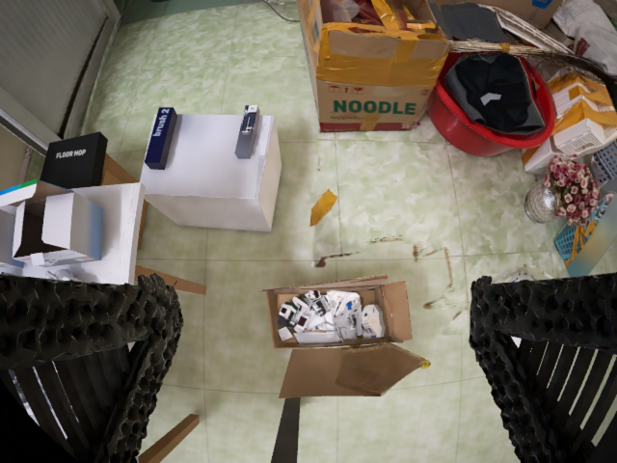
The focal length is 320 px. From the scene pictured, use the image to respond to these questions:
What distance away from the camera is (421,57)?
2.285 ft

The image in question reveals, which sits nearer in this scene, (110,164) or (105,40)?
(110,164)

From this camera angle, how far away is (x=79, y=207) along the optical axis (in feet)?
1.097

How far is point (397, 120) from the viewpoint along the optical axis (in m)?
0.996

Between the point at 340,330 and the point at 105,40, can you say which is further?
the point at 105,40

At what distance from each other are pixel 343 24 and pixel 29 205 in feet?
2.354

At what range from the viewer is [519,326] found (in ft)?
0.200

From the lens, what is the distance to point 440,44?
64.6 centimetres

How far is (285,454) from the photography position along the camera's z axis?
1.462 ft

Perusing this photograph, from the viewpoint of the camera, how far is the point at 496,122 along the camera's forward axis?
31.56 inches

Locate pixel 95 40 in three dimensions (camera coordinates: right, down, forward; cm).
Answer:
(-97.9, -88.1, 105.5)

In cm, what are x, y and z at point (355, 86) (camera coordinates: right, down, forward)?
(13.0, -40.2, 81.7)

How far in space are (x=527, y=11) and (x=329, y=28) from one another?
109.9cm

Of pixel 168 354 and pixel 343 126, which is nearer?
pixel 168 354

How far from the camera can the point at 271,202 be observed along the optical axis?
90.1 centimetres

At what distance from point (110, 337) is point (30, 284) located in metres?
0.023

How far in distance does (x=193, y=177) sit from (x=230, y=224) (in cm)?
23.3
